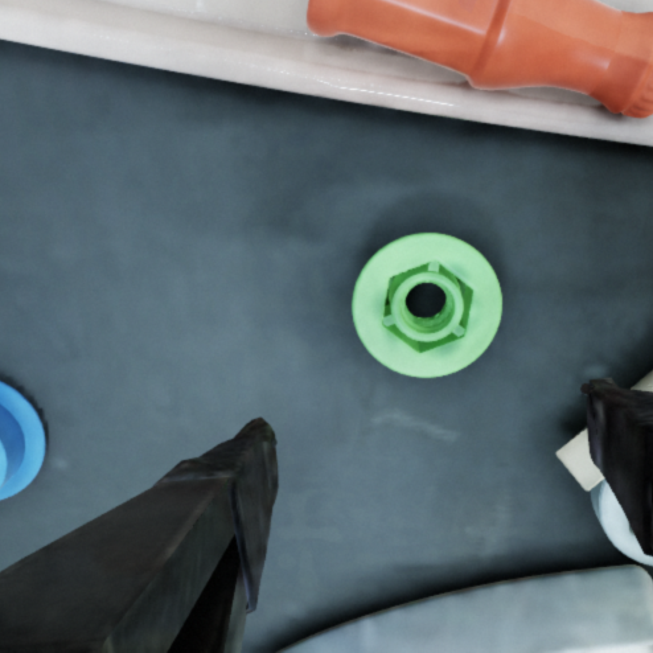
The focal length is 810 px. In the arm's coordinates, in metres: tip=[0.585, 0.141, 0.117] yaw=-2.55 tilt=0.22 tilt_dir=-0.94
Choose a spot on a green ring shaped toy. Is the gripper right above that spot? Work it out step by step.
Green ring shaped toy: pixel (380, 331)
Going straight down, the gripper lands at: (415, 334)
Offset right in the image ≈ -0.009 m
Offset up in the image ≈ 0.005 m
Image right, in the arm's axes = (cos(yaw), sin(yaw)) = (cos(-2.55), sin(-2.55)) = (-0.830, -0.558)
Image up, in the arm's axes = (-sin(yaw), cos(yaw)) = (0.558, -0.830)
Move = offset right × image right + offset up × image up = -0.009 × (-0.830, -0.558) + 0.005 × (0.558, -0.830) = (0.010, 0.001) m
Goal = tip + move = (0.585, 0.141) + (0.010, 0.001) = (0.595, 0.142) m
Distance to move = √(0.010² + 0.001²) = 0.010 m
Lined up (within 0.02 m)? 0.010 < 0.02, so yes
